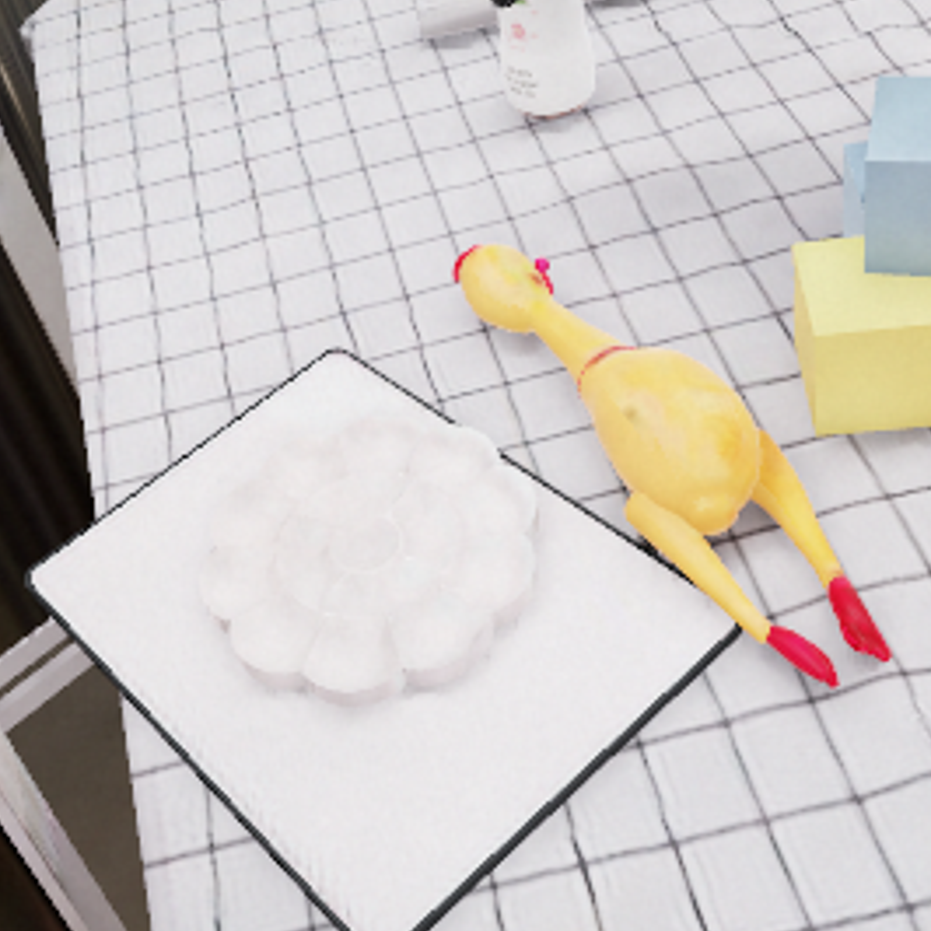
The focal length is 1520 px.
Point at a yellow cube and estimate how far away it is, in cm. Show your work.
Pixel: (862, 327)
Edges: (876, 273), (890, 430)
Size in the image = sqrt((890 - 876)^2 + (430 - 273)^2) = 158 px
Real size ≈ 8.2 cm
Depth = focal length * real size / size in the image = 1520 * 8.2 / 158 = 78.9 cm
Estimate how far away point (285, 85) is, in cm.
115.4
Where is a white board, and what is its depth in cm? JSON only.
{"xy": [474, 785], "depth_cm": 67.2}
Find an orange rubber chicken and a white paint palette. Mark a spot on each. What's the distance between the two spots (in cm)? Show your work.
Orange rubber chicken: pixel (691, 463), depth ≈ 71.4 cm
White paint palette: pixel (446, 530), depth ≈ 77.5 cm
Offset across the image ≈ 11.6 cm
Depth offset = 77.5 - 71.4 = 6.1 cm
Distance = sqrt(offset across the image^2 + depth offset^2) = sqrt(11.6^2 + 6.1^2) = 13.1 cm
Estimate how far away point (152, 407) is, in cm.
91.3
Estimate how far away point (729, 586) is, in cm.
70.1
